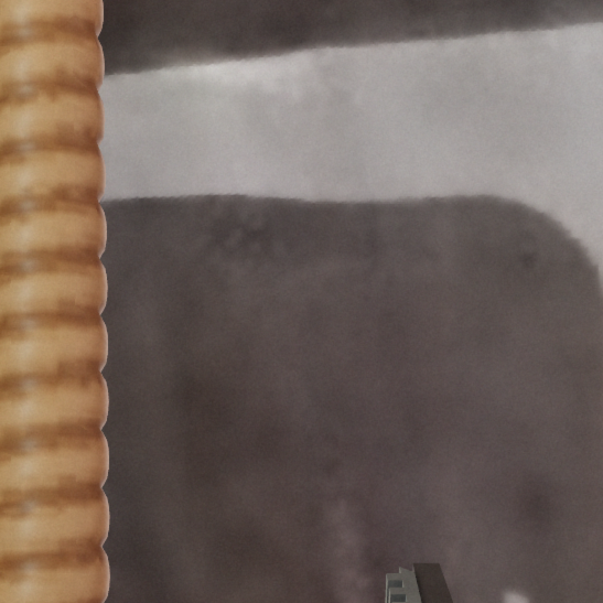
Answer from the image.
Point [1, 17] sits 18.9 cm from the camera.
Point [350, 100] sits 43.0 cm from the camera.
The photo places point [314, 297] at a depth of 41.7 cm.
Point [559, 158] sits 43.0 cm from the camera.
